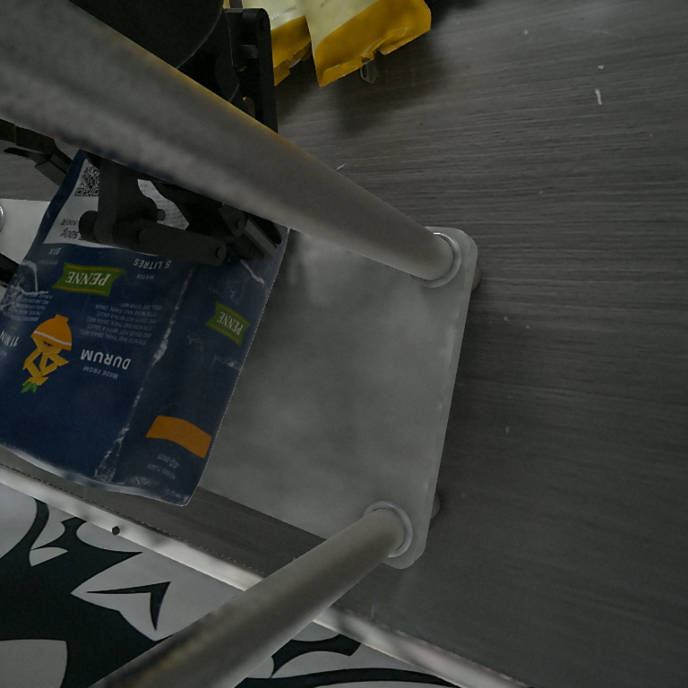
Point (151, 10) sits 14.2 cm from the camera.
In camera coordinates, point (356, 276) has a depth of 31.2 cm.
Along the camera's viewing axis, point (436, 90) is 35.9 cm out.
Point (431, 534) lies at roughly 35.1 cm from the camera.
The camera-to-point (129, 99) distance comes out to 9.8 cm.
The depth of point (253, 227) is 25.3 cm.
